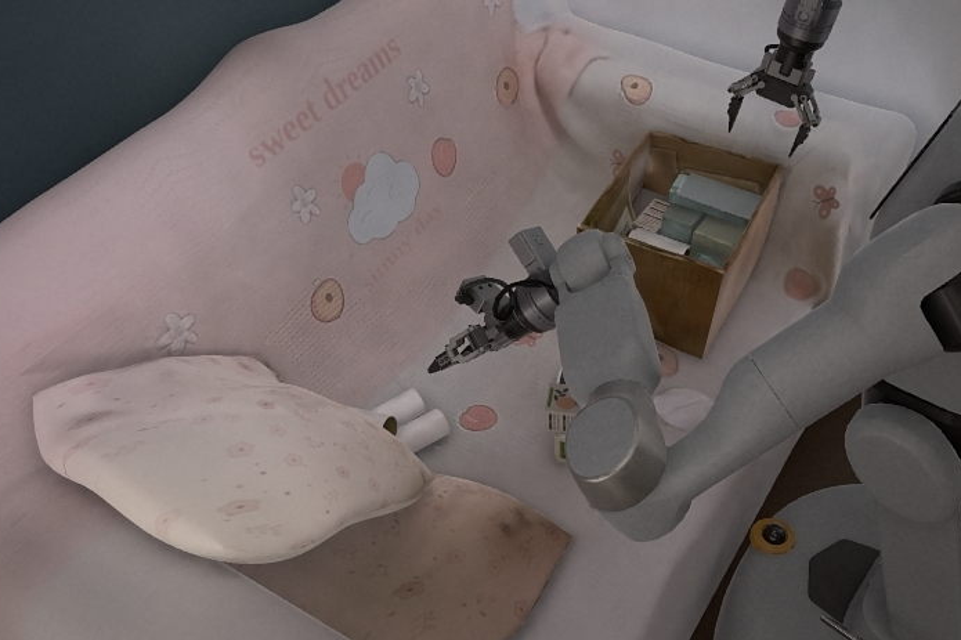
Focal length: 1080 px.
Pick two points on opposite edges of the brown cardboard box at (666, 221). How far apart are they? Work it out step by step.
True size ≈ 29.8 cm
Endpoints: (605, 188), (752, 269)
Size in the image = sqrt((752 - 605)^2 + (269 - 188)^2) = 168 px
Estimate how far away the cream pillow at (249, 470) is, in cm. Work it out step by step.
True size ≈ 38.9 cm
Endpoints: (70, 380), (353, 523)
Size in the image = sqrt((353 - 70)^2 + (523 - 380)^2) = 317 px
Distance from the camera = focal length * true size / size in the image = 1080 * 38.9 / 317 = 132.5 cm
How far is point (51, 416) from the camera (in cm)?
127.5
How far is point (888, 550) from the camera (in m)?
1.42
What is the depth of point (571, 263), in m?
1.30
